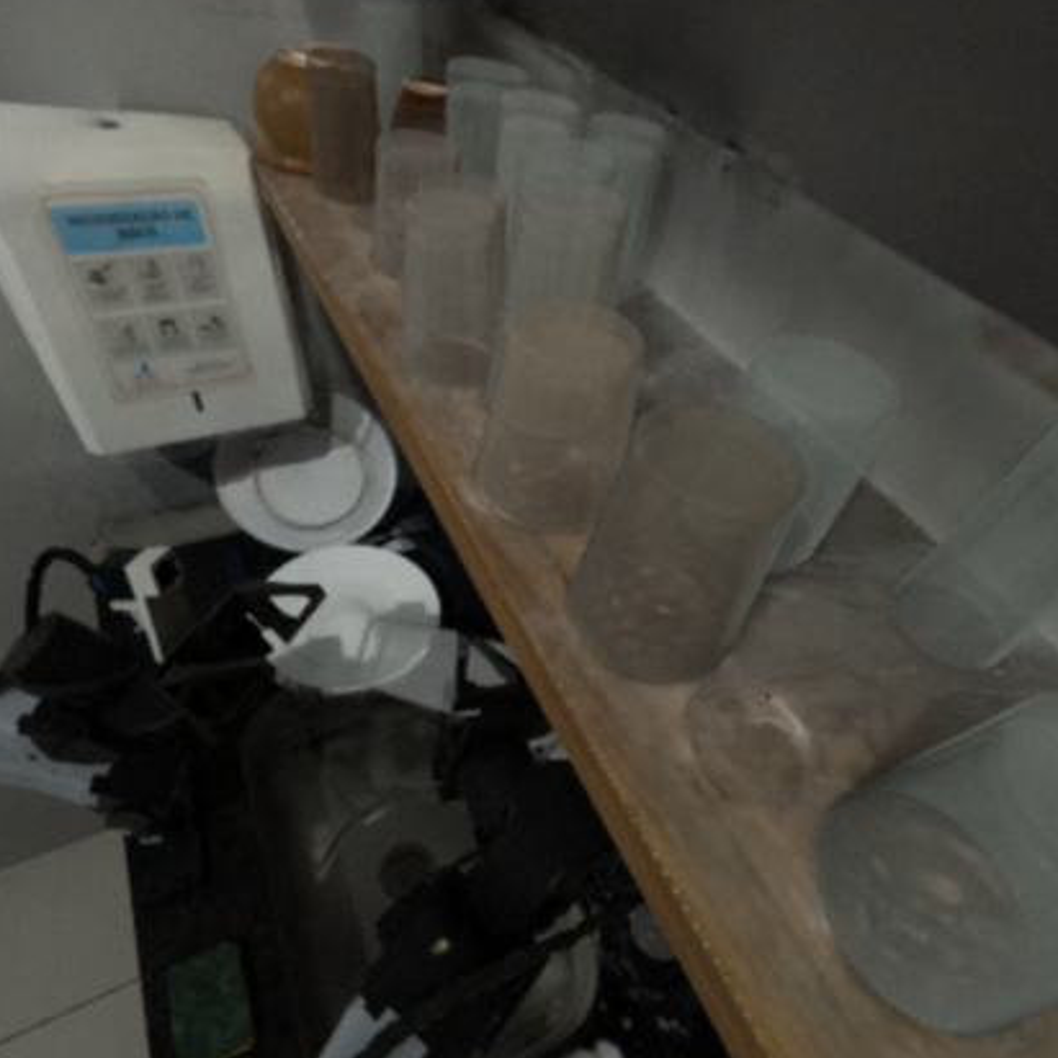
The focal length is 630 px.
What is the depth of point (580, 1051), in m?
0.689
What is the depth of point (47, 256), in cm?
59.9
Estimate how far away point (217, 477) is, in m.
0.953
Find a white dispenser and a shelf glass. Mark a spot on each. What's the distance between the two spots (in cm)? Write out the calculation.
White dispenser: at (173, 276), depth ≈ 66.1 cm
Shelf glass: at (544, 418), depth ≈ 31.9 cm
Offset across the image ≈ 45.9 cm
Depth offset = 66.1 - 31.9 = 34.2 cm
Distance = √(offset across the image² + depth offset²) = √(45.9² + 34.2²) = 57.2 cm
